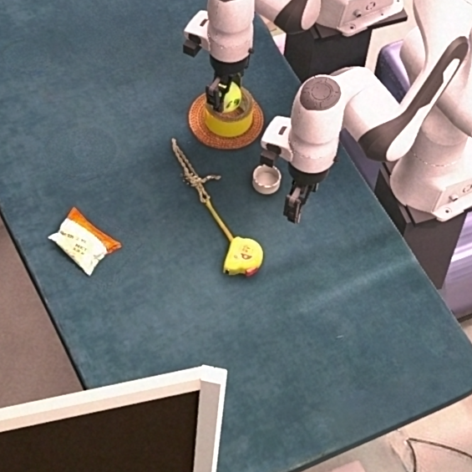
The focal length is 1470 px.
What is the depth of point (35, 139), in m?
3.011
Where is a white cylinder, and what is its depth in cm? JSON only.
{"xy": [268, 184], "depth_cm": 296.9}
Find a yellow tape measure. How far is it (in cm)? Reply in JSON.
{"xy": [246, 263], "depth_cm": 283.0}
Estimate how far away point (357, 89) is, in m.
2.507
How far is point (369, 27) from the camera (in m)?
3.191
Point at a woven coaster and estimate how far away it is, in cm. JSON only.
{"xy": [195, 116], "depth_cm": 305.1}
